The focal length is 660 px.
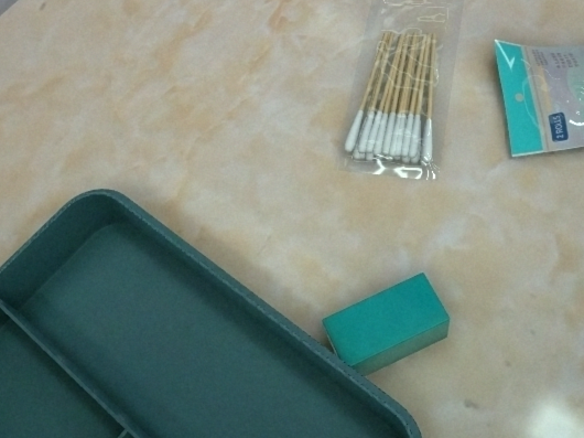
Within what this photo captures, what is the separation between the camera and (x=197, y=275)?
0.341 meters

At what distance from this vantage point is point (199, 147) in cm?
38.3

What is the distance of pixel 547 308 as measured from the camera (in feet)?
1.004

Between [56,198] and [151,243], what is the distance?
7.0 cm

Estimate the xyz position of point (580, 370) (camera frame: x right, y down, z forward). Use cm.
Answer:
(12.9, 6.7, 29.1)

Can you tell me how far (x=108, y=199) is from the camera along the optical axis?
0.341m

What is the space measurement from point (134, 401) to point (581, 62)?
29.2 cm

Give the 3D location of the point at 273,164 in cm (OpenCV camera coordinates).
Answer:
(-1.0, -3.0, 36.9)

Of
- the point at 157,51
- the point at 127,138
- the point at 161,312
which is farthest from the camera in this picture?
the point at 157,51

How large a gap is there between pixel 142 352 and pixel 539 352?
0.189 metres

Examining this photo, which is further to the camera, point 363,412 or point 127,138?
point 127,138

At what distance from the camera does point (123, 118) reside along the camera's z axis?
402 millimetres

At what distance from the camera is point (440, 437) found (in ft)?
0.943

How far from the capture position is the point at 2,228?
0.378 m

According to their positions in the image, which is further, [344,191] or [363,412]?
[344,191]

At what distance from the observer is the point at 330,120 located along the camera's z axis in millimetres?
377

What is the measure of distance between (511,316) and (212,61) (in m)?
0.236
